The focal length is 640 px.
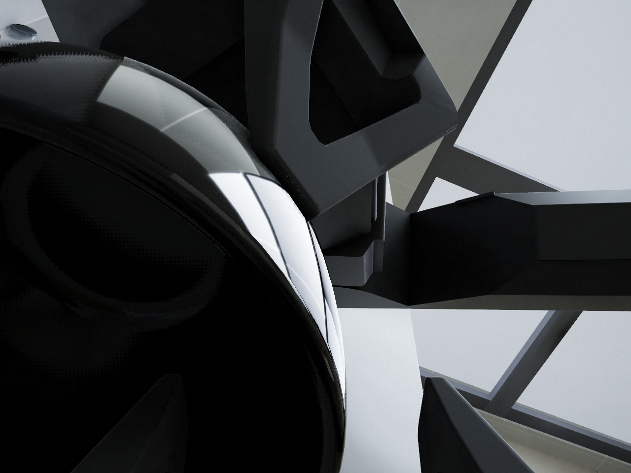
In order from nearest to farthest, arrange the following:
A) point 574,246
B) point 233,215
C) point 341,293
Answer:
point 233,215, point 574,246, point 341,293

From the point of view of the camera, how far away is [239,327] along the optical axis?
14.9cm

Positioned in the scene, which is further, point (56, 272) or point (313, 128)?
point (313, 128)

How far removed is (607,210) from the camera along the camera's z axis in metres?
0.473

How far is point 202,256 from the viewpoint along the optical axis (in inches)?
5.93

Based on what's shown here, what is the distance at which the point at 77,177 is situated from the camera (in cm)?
14.2

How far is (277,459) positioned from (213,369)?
0.034 m

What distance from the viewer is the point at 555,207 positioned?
0.483 meters

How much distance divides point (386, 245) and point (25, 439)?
418mm

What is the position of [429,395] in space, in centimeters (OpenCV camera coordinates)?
(1.8, 2.6, 10.4)

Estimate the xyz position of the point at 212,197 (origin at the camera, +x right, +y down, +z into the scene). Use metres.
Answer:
(-0.012, -0.005, 0.077)

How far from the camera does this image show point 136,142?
74 mm

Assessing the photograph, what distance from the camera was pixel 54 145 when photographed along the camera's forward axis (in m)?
0.072

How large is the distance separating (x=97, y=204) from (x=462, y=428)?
0.096 metres

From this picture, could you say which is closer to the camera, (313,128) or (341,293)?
(313,128)

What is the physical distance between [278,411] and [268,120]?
0.202 feet

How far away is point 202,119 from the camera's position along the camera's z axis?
0.092 meters

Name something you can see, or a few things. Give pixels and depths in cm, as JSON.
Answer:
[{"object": "dark round cylinder", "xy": [17, 29], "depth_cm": 91.5}]
